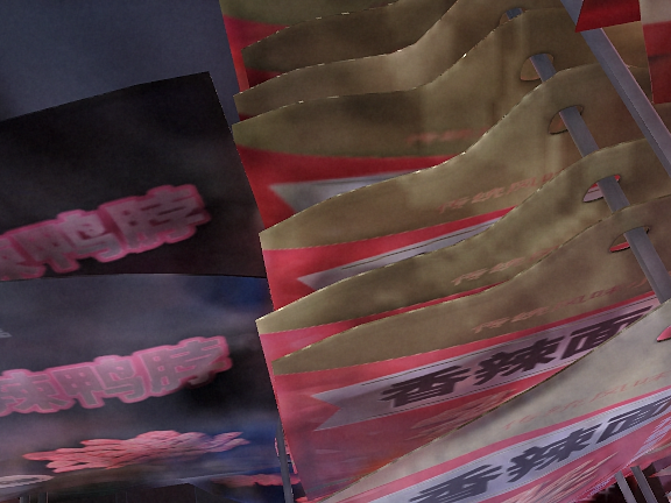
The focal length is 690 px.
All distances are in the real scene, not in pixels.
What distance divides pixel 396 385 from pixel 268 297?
6.8 cm

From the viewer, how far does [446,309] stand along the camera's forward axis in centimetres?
21.8

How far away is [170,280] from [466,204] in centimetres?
12.0

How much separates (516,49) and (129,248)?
6.50 inches

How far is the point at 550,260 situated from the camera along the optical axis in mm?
207

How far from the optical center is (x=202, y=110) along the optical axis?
236 millimetres

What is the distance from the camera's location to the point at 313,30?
0.298m

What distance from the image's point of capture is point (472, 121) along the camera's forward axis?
0.906 ft

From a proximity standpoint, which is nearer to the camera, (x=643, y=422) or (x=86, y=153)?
(x=86, y=153)

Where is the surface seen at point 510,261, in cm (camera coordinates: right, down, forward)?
(6.3, 0.4, 24.7)

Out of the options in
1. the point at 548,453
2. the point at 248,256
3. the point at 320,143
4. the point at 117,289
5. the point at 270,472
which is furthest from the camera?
the point at 270,472

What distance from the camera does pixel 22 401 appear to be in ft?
0.884

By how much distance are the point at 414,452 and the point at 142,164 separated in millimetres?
136

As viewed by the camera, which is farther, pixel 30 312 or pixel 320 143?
pixel 320 143

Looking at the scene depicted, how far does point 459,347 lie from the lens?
24.9cm

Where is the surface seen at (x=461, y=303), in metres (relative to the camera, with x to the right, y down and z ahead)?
(0.040, 0.016, 0.217)

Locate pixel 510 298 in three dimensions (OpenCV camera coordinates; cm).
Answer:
(5.8, 1.6, 22.5)

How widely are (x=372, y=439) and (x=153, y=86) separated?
0.597ft

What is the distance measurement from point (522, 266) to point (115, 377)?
15.9 centimetres

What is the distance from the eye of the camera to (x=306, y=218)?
0.791 ft

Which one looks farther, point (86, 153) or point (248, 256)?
point (248, 256)

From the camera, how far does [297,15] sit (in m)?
0.330

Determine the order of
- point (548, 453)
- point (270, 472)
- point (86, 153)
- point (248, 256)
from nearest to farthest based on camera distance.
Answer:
point (86, 153) → point (548, 453) → point (248, 256) → point (270, 472)
